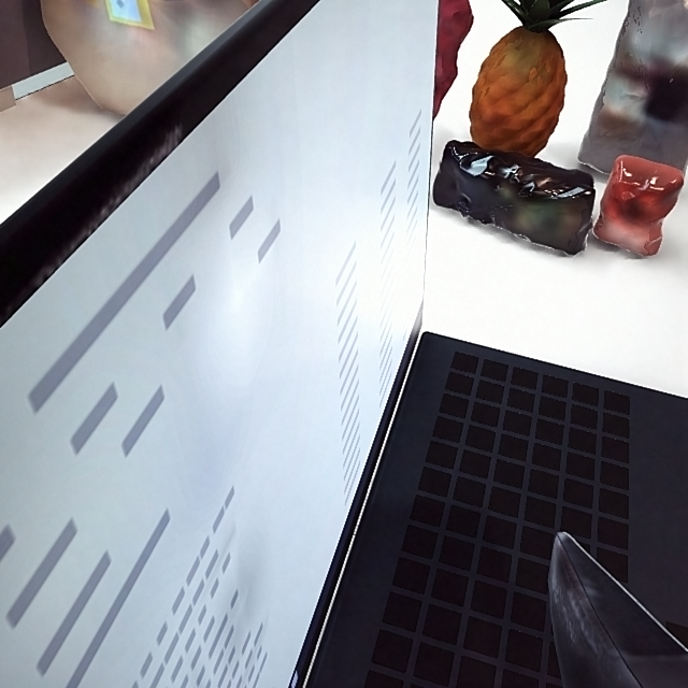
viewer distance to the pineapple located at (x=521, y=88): 23.1 inches.
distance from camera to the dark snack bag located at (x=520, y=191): 21.9 inches.
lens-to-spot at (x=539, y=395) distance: 17.3 inches.
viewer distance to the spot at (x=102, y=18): 23.9 inches.
